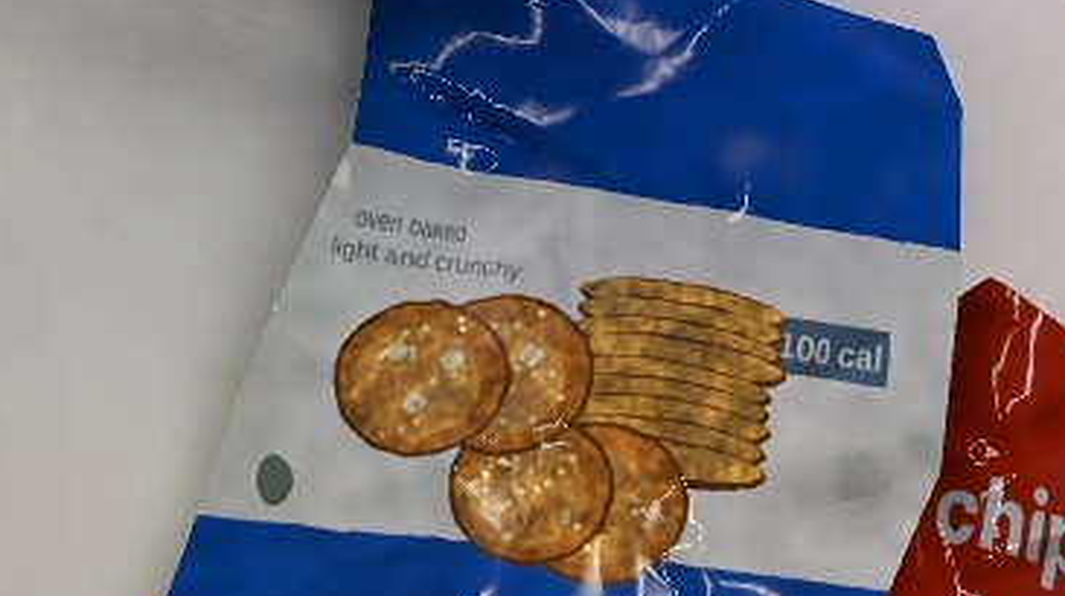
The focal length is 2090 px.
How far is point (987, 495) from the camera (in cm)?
40.8
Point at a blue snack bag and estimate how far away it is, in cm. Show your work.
Position in the image: (638, 251)
Endpoints: (285, 283), (954, 344)
Apparent size = sqrt((954 - 285)**2 + (344 - 283)**2) = 672 px
Actual size ~ 13.2 cm
Depth = focal length * actual size / apparent size = 2090 * 13.2 / 672 = 41.1 cm
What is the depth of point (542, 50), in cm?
44.2
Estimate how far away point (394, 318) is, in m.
0.404
